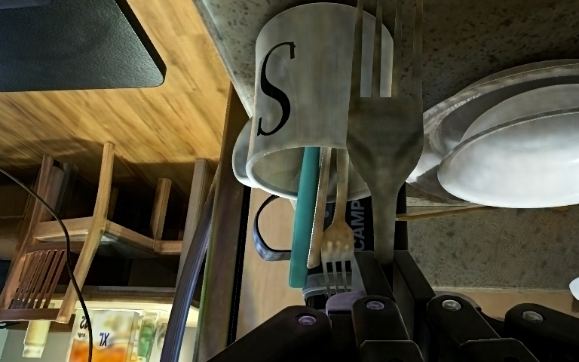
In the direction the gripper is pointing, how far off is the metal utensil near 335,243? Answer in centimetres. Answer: Approx. 17.4 cm
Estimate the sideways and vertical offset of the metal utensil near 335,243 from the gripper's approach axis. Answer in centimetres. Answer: Right: 0.3 cm; down: 5.7 cm
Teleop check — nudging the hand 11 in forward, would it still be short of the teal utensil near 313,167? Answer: Nope
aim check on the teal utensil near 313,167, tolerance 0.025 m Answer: Yep
